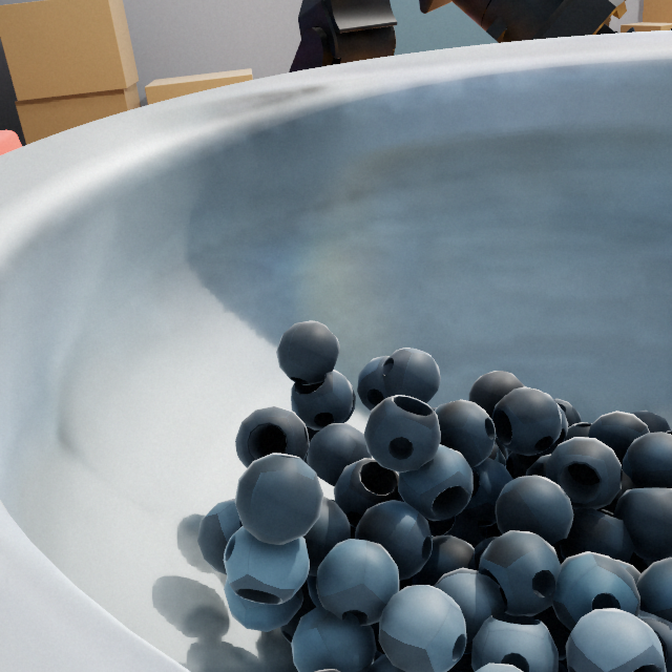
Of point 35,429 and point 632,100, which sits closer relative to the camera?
point 35,429

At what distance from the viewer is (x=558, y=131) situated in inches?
11.53

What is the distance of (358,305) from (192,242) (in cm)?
7.4

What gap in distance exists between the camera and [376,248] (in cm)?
29.9

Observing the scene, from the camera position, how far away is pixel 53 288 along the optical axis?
7.22 inches

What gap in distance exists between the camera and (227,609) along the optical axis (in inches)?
7.05

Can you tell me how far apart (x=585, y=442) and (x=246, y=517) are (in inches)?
3.33

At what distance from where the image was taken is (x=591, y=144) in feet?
0.964

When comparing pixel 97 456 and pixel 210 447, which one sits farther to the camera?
pixel 210 447

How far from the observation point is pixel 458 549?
17.2 cm

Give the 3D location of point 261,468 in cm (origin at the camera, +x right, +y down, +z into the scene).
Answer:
(-1.4, 2.6, 14.2)

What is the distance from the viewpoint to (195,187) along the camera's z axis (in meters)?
0.241

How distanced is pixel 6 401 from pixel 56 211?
0.171 ft

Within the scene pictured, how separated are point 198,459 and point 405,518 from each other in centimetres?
8.1

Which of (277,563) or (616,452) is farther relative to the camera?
(616,452)

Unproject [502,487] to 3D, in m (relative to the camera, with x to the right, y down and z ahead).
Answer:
(0.042, 0.038, 0.182)

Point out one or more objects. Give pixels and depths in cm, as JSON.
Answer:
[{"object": "bead", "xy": [303, 359], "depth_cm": 19.5}]

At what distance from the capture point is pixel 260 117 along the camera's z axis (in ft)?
0.833
